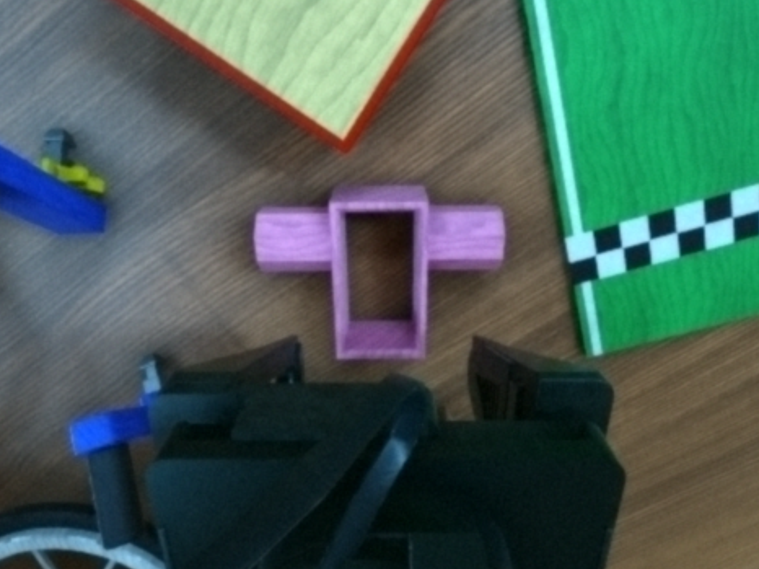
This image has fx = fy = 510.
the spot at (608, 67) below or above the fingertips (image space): above
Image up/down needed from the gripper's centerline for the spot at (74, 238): up
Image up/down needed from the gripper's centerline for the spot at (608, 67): up
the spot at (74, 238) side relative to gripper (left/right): left
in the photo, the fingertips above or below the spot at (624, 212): below
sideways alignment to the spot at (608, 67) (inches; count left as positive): -4
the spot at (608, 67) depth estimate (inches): 8
